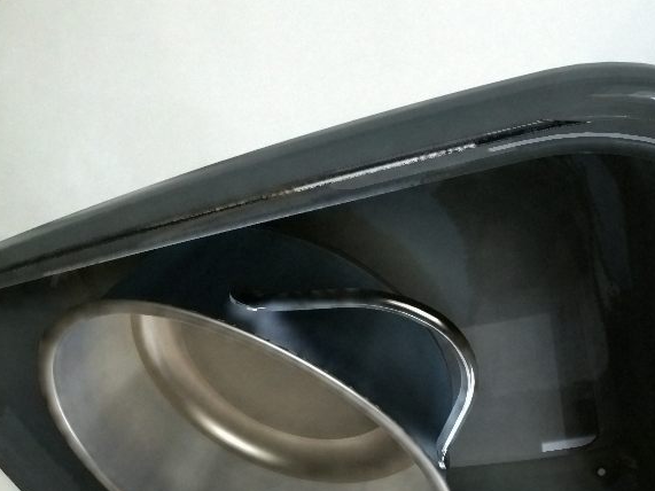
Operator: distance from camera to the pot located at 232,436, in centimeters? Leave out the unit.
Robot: 20.0
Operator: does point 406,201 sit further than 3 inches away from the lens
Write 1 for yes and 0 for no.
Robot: 1
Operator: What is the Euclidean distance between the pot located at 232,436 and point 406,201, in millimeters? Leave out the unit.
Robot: 125
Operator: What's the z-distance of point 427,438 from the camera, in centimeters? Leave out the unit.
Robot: 11.3
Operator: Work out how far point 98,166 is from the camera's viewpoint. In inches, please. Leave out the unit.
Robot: 3.2
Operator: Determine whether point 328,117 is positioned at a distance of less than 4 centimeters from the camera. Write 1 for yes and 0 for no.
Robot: 0
